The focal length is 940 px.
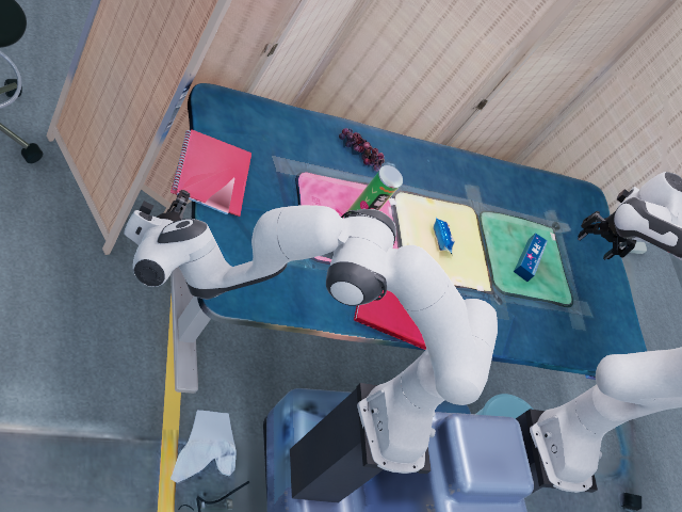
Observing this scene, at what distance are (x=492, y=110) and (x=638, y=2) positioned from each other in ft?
1.782

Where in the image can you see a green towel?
(556, 277)

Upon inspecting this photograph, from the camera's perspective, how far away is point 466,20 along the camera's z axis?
2.793 meters

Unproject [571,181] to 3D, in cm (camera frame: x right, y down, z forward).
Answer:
(75.8, -24.3, 310.3)

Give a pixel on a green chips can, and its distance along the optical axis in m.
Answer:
(374,200), 2.440 m

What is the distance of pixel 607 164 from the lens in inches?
124.07

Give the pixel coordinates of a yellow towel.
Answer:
(469, 229)

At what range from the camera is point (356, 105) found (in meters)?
3.188

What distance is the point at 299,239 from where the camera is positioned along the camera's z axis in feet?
6.092

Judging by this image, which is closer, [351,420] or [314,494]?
[351,420]

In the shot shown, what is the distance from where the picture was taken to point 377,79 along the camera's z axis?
3.084m

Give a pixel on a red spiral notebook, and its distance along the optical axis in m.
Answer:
[218, 179], 2.416 m

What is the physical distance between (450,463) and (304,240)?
767 millimetres

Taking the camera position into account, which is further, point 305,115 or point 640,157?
point 640,157

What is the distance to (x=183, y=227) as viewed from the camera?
2016mm

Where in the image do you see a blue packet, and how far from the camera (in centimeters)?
[448, 244], 261.2 centimeters

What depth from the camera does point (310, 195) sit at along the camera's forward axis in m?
2.531

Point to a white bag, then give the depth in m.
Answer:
(215, 442), 2.830 m

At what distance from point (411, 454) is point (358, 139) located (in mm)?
952

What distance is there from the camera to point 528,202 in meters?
2.945

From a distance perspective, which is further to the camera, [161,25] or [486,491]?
[161,25]

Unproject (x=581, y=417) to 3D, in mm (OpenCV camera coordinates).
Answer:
(594, 399, 2333)

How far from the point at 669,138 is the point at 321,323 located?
4.376ft
